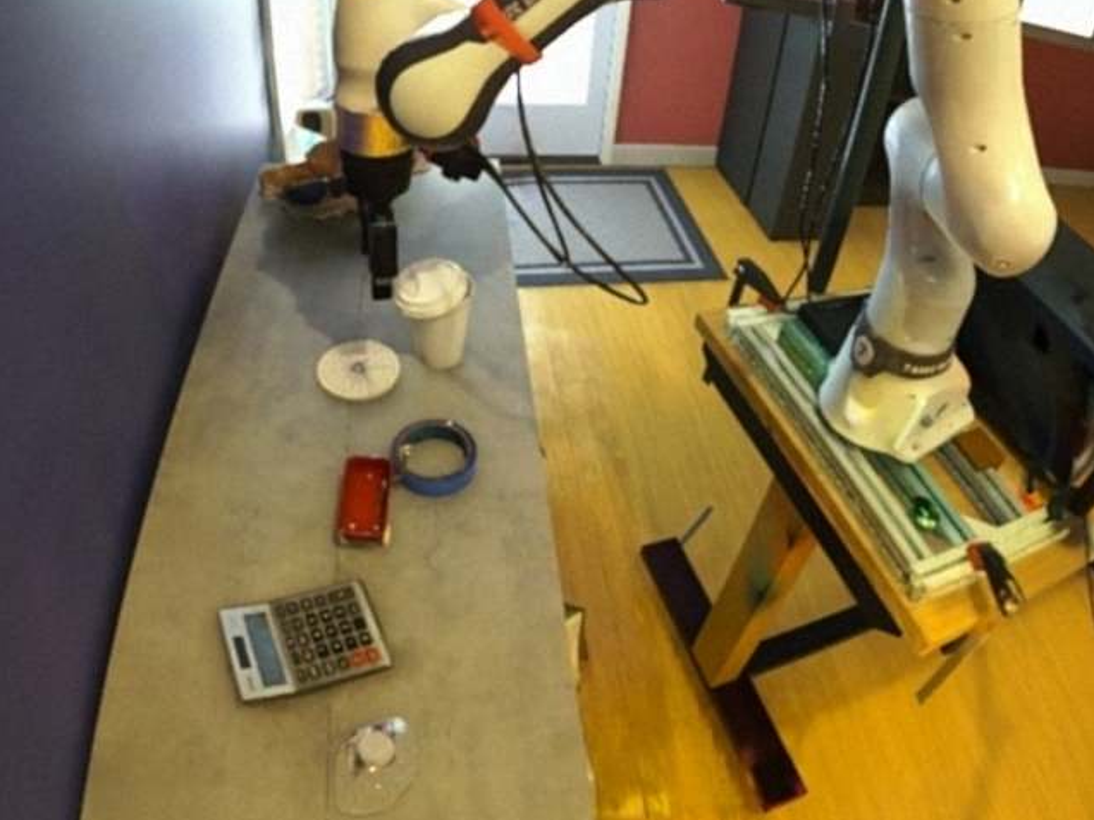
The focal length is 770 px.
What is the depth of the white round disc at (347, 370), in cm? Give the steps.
Real size ≈ 10.4 cm
Endpoints: (316, 370), (398, 370)
Apparent size = 398 − 316 = 82 px
Distance from the camera = focal length × real size / apparent size = 770 × 10.4 / 82 = 97.7 cm
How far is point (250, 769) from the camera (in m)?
0.557
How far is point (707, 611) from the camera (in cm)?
140.2
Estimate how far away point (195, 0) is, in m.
1.031
